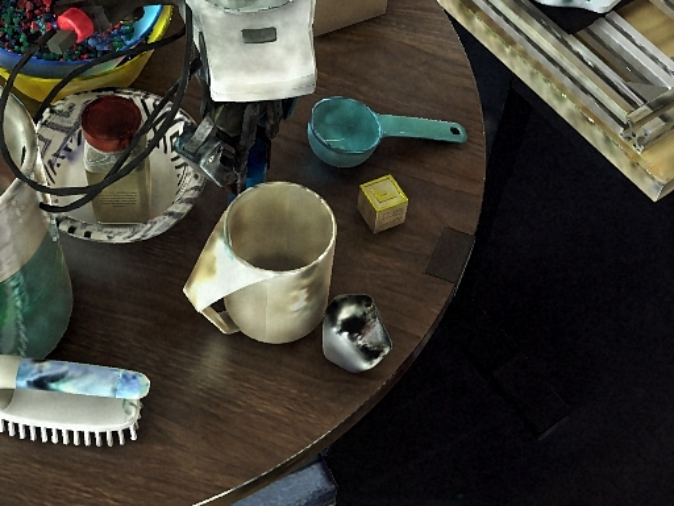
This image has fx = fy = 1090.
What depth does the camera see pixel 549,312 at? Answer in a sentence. From where the picture was taken, pixel 549,312 is about 2068 mm away.
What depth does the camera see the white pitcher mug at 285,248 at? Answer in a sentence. From where the picture was taken, the white pitcher mug at 285,248 is about 846 mm away.
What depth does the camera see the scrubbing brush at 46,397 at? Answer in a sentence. From where the picture was taken, the scrubbing brush at 46,397 is about 758 mm away.
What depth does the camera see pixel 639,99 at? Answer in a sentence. From where the picture was taken, pixel 639,99 is about 1284 mm away.
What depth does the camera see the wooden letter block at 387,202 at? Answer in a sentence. From where the picture was taken, the wooden letter block at 387,202 is about 868 mm away.
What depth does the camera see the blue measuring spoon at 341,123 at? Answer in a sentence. From where the picture was taken, the blue measuring spoon at 341,123 is about 936 mm away.
